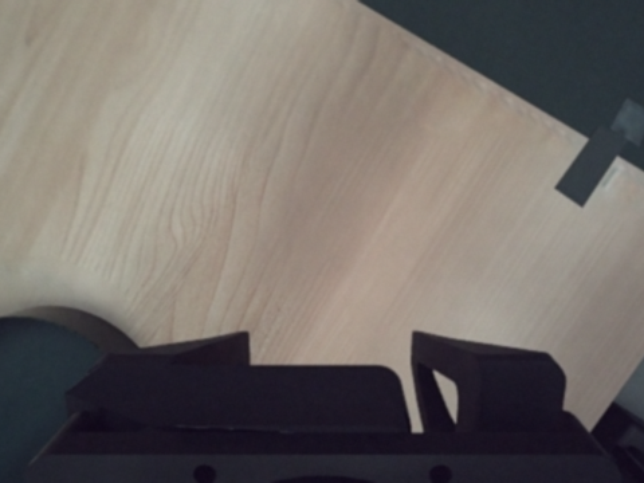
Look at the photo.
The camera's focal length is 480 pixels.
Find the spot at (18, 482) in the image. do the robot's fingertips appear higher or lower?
Higher
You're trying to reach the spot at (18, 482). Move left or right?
Left
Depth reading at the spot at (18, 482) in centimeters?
Roughly 32.8 centimeters
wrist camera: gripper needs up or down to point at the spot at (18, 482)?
Down
